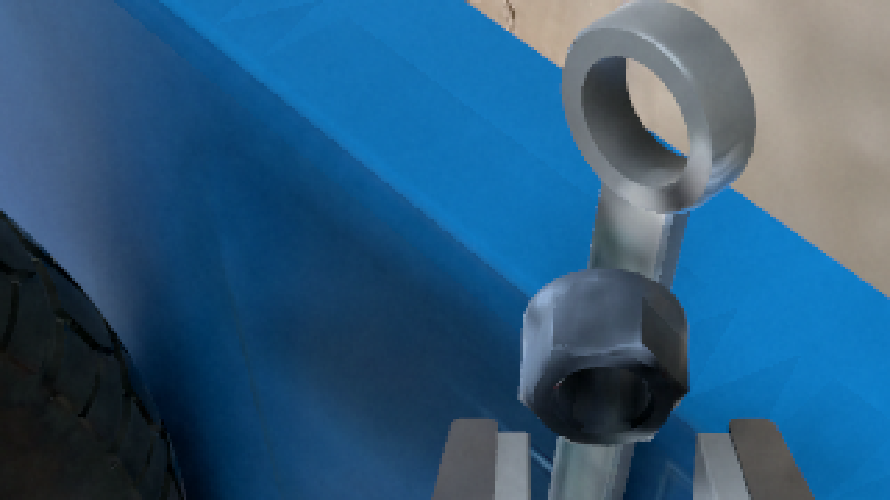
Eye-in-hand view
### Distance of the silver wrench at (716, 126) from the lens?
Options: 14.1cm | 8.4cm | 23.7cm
14.1cm

